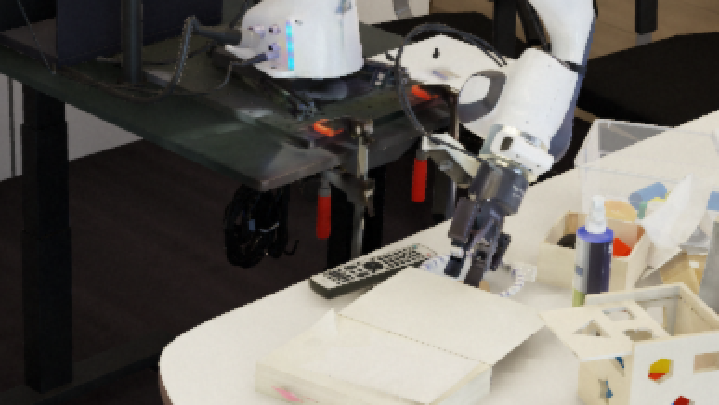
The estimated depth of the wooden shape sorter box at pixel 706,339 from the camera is 2.52 m.
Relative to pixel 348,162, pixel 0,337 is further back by 1.20 m.
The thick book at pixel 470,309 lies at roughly 2.78 m from the camera.
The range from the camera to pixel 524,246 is 3.06 m.
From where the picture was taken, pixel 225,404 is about 2.61 m away.
